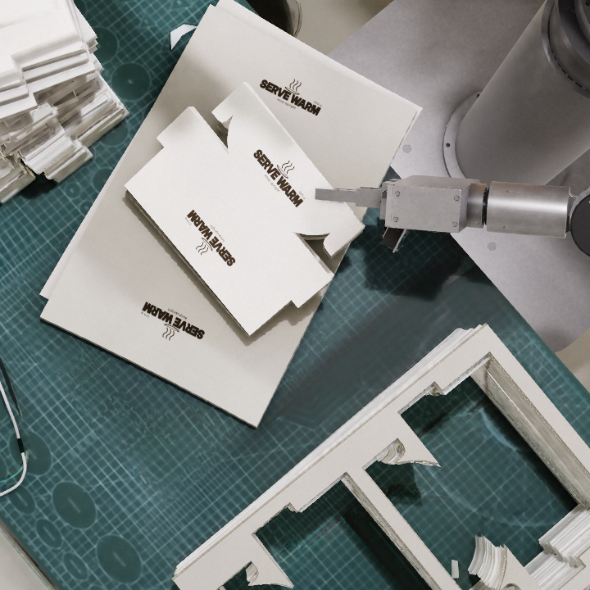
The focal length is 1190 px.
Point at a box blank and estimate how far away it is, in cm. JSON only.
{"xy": [246, 238], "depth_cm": 129.4}
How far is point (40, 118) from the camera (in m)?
1.180
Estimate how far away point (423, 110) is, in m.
1.814
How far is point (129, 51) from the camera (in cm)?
139.9
